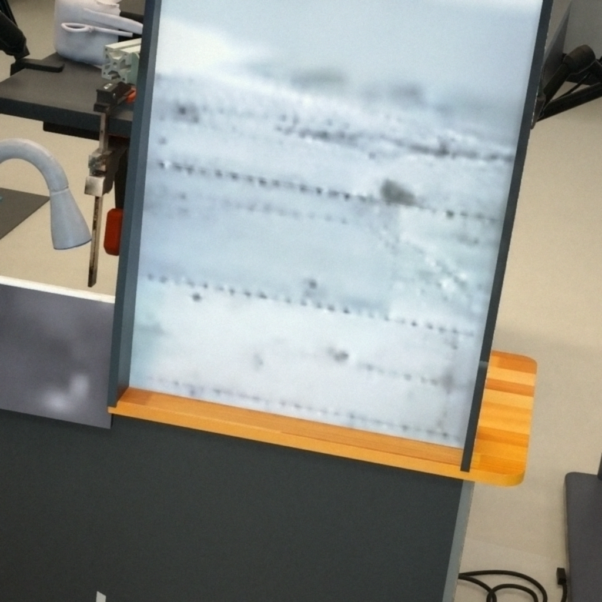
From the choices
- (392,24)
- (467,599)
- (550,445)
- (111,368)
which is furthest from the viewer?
(550,445)

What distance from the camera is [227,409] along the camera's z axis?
5.275ft

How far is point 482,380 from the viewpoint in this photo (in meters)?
1.51

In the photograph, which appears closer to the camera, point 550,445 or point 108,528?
point 108,528

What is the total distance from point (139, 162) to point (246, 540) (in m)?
0.39

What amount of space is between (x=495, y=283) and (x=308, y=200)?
18.7cm

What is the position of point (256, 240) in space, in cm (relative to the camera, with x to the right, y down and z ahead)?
(-4.2, -5.6, 154.9)

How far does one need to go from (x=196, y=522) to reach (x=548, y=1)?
60.9 cm

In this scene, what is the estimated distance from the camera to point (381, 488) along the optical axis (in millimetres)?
1591

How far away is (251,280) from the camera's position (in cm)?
156.4

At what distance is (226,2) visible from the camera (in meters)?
1.48

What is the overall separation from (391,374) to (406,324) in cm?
5.3

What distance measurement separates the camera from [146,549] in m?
1.66

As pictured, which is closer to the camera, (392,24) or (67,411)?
(392,24)

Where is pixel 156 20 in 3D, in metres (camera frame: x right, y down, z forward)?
(-0.128, -0.247, 1.479)

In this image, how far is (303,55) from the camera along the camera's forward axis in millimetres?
1478

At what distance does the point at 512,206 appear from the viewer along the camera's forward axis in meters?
1.46

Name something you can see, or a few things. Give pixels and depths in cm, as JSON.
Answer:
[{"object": "grey faucet spout", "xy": [66, 237], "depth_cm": 160.0}]
